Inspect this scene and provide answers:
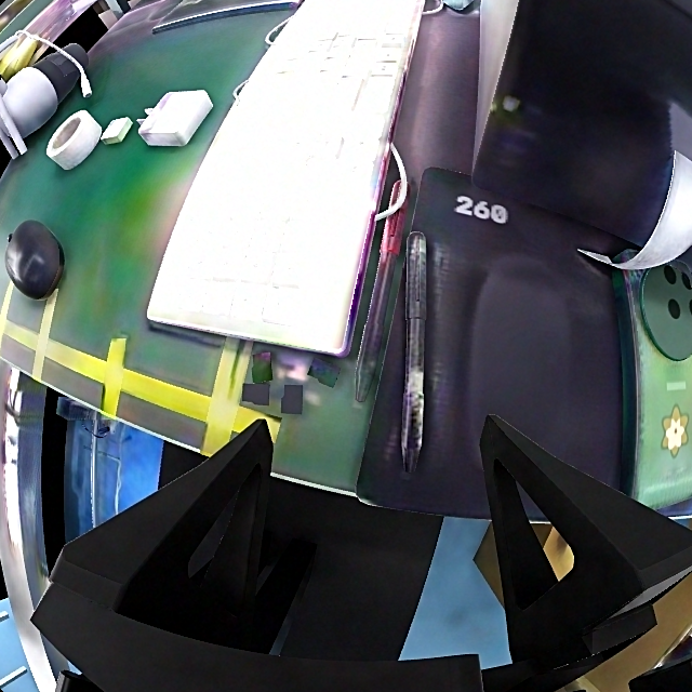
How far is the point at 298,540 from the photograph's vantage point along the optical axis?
603mm

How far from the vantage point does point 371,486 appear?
0.536 ft

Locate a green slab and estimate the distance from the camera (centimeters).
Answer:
(647, 347), 14.5 centimeters

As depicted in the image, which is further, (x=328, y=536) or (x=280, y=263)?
(x=328, y=536)

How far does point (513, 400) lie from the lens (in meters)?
0.164

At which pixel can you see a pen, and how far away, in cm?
(413, 373), 16.1 cm

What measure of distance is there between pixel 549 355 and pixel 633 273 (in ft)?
0.261

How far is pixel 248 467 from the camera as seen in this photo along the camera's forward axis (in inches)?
3.53

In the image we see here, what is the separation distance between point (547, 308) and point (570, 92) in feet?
0.382

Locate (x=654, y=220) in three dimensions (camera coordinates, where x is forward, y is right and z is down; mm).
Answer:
(135, 181, -76)

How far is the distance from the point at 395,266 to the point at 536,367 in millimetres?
94

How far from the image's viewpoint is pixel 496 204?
18.2cm

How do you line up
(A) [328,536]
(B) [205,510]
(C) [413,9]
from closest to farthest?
(B) [205,510]
(C) [413,9]
(A) [328,536]

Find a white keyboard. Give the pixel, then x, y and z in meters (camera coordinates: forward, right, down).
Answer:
[300, 212], at (0.171, -0.025, -0.070)

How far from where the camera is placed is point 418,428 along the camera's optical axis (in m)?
0.157

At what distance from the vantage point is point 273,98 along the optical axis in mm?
198

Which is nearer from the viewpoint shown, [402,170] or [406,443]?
[406,443]

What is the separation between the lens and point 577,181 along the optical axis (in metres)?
0.139

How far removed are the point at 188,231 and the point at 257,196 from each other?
4.9 centimetres

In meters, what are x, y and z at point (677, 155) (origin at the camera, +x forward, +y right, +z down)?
(0.085, 0.148, -0.088)
